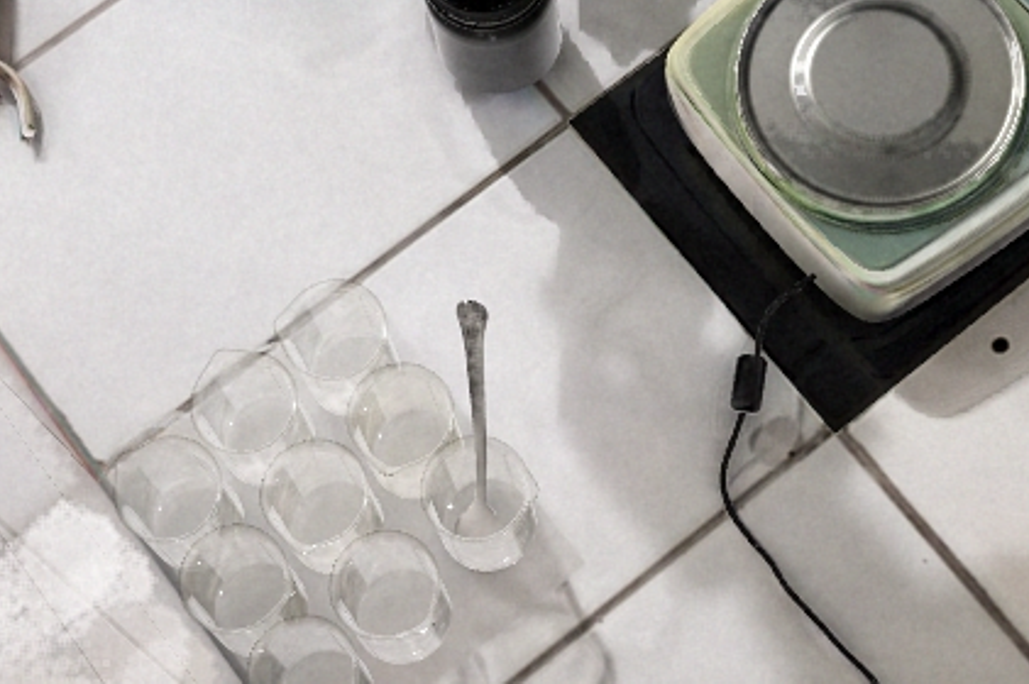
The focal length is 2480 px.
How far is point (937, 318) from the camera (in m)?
1.195
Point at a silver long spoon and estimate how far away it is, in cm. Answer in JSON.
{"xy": [477, 511], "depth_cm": 113.0}
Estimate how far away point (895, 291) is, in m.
1.148
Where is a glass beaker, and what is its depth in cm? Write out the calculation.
Pixel: (402, 629)
Edge pixels: (354, 634), (432, 556)
Apparent size = √((432 − 354)² + (634 − 556)²) = 110 px
True size ≈ 4.7 cm
Distance = focal length × true size ÷ apparent size = 2480 × 4.7 ÷ 110 = 106.0 cm
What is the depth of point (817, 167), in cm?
115.8
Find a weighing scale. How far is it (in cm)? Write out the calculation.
Pixel: (917, 118)
Edge pixels: (736, 80), (1025, 80)
Apparent size = 1025 − 736 = 289 px
True size ≈ 13.6 cm
Distance = focal length × true size ÷ apparent size = 2480 × 13.6 ÷ 289 = 116.7 cm
